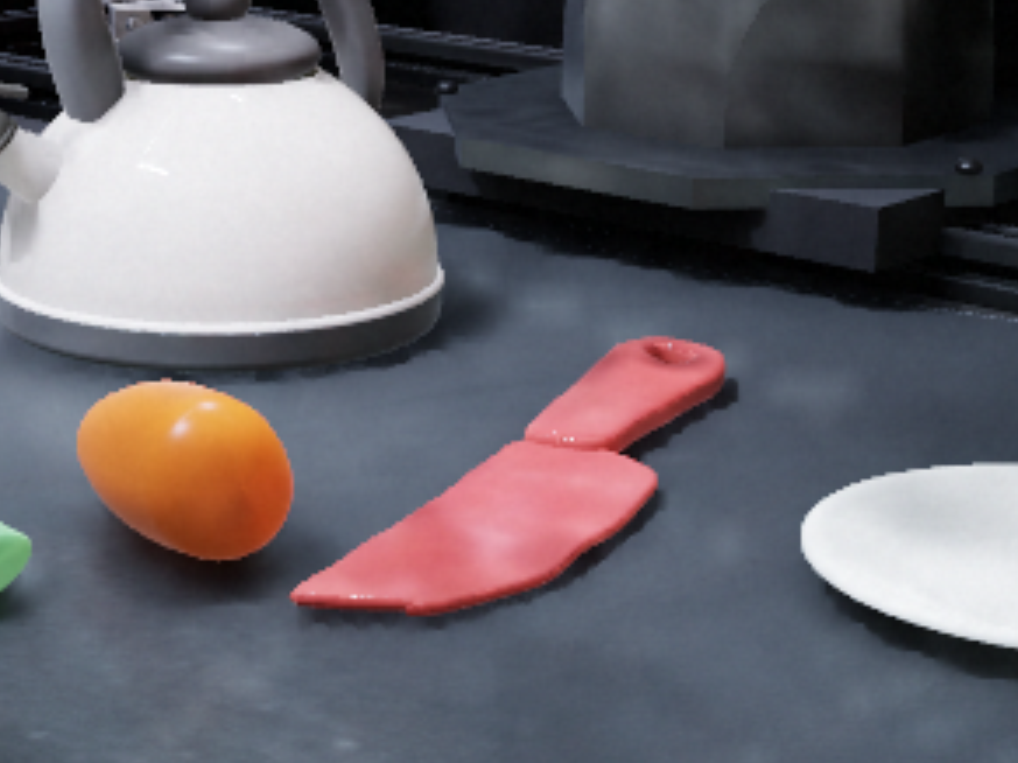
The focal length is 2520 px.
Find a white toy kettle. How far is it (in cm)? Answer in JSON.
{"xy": [204, 243], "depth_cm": 63.3}
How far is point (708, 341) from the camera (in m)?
0.669
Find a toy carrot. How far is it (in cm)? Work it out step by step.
Pixel: (141, 460)
Edge pixels: (149, 538), (222, 392)
Apparent size = sqrt((222 - 149)^2 + (538 - 392)^2) = 163 px
True size: about 3.3 cm
Distance = focal length * true size / apparent size = 2520 * 3.3 / 163 = 51.0 cm
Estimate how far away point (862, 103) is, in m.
0.742
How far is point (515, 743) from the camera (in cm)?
42.5
